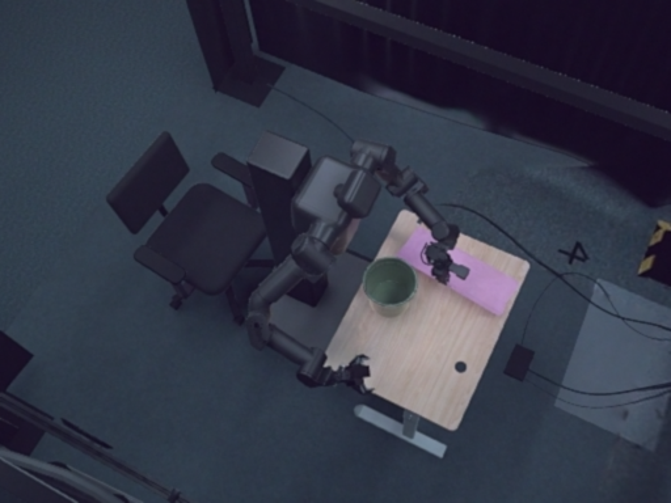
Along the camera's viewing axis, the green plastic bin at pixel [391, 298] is 3.21 m out.
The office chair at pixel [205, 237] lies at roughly 3.58 m from the camera.
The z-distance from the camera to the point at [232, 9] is 3.93 m.
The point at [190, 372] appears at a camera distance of 3.77 m.
